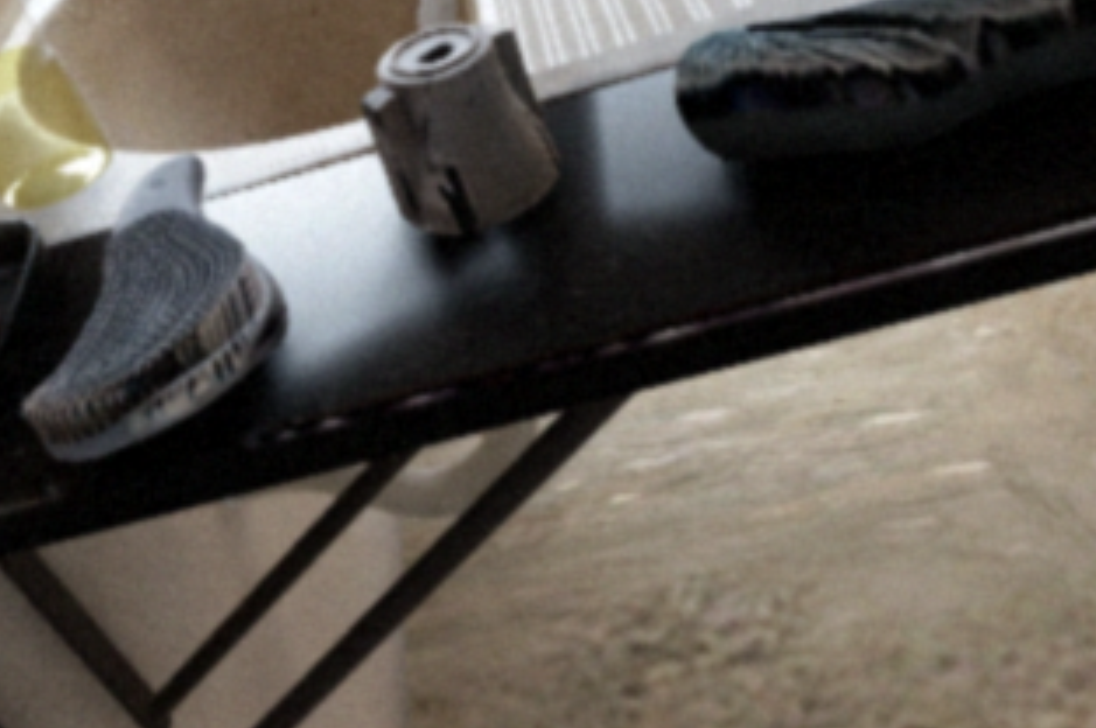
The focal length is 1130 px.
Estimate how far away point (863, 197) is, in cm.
36.0
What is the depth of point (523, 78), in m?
0.411
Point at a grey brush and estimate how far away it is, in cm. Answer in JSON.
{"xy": [183, 295], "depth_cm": 35.9}
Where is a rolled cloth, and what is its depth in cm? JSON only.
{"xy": [1066, 19], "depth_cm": 35.3}
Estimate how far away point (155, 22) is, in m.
0.840
